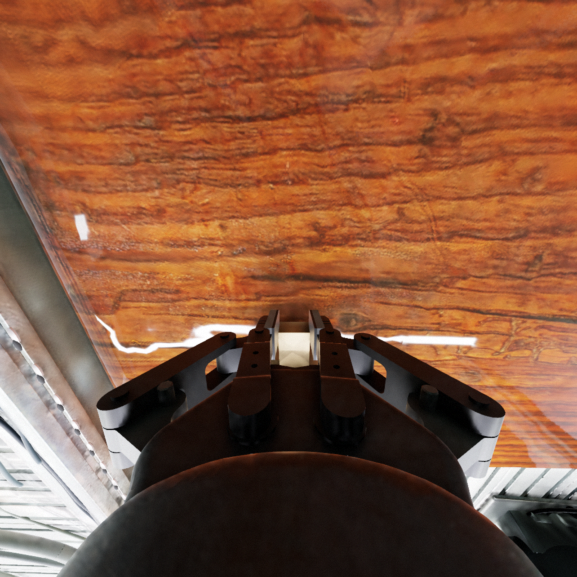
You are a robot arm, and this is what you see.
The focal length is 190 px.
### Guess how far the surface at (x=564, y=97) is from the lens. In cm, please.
13.7

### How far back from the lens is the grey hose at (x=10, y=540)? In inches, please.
9.1

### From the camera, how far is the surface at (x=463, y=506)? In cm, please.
2.3

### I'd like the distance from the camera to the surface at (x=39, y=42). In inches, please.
5.1

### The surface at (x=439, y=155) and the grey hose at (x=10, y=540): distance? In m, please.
0.605

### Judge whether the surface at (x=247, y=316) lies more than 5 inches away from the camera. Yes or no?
Yes

